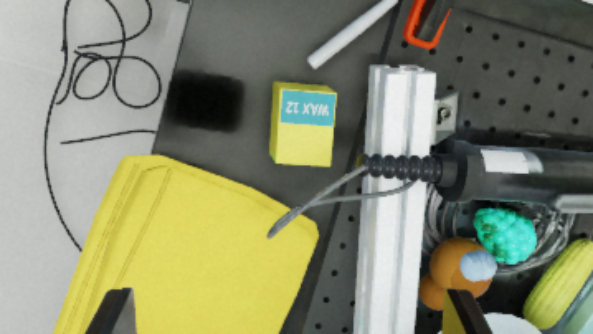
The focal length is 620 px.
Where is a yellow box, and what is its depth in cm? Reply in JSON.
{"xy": [299, 114], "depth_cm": 47.5}
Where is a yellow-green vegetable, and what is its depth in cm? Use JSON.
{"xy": [552, 303], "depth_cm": 54.7}
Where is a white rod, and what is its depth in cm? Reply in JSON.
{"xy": [364, 20], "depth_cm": 48.8}
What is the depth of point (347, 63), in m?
0.51
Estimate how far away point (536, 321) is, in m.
0.55
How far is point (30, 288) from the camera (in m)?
1.23
